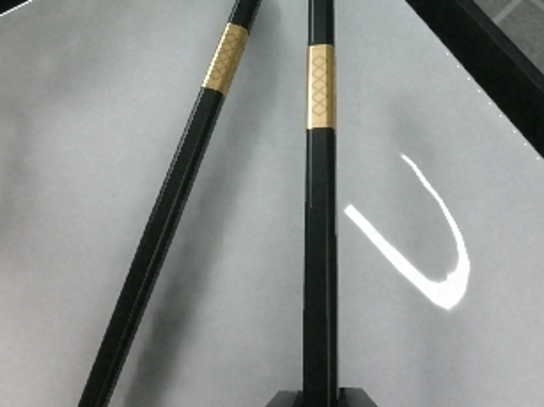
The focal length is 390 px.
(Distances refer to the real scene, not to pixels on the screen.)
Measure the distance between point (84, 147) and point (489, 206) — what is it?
0.127 m

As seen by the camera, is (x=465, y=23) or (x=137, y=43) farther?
(x=137, y=43)

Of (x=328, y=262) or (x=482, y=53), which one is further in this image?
(x=482, y=53)

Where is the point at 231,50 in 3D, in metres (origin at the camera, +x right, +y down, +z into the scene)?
(-0.012, -0.048, 0.121)

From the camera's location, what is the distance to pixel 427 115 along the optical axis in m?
0.115

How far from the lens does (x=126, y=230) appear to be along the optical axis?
0.124m

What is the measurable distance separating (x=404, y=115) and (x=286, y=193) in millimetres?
45

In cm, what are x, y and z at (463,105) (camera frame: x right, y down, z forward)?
(5.7, -3.0, 10.9)

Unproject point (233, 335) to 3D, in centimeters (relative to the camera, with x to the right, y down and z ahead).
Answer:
(-1.0, 3.6, 11.3)

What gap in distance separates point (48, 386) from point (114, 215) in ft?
0.159

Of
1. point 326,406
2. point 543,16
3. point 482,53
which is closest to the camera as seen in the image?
point 326,406

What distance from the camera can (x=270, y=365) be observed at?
10.9cm

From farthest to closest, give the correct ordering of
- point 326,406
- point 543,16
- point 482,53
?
point 543,16 → point 482,53 → point 326,406

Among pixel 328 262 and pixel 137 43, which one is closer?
pixel 328 262

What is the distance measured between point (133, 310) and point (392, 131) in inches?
3.53

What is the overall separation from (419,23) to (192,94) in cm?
7.6

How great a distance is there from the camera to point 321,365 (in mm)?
76

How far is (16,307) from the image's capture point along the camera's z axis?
0.123 m

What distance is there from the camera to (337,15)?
12.4 centimetres

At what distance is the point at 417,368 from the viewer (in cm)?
10.4

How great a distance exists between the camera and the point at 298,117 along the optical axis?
0.126 meters

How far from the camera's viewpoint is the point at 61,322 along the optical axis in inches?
4.73

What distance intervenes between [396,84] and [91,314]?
0.113 meters
